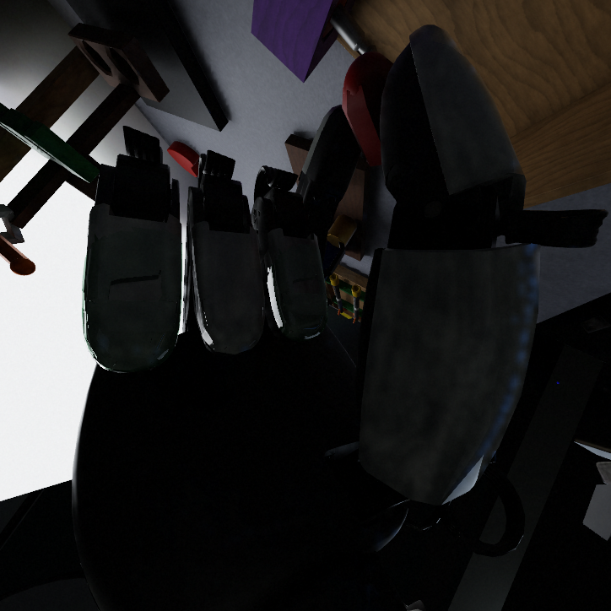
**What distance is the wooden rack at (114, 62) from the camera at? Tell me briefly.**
Estimated at 0.214 m.

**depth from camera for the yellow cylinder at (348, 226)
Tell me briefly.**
Somewhere near 0.291 m.

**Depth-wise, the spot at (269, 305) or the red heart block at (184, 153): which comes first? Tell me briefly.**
Closer: the spot at (269, 305)

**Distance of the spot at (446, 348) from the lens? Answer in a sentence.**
That's 0.043 m.

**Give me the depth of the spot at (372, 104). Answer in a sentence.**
It's roughly 0.074 m from the lens.

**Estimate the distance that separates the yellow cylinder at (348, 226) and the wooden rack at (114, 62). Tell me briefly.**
~0.254 m

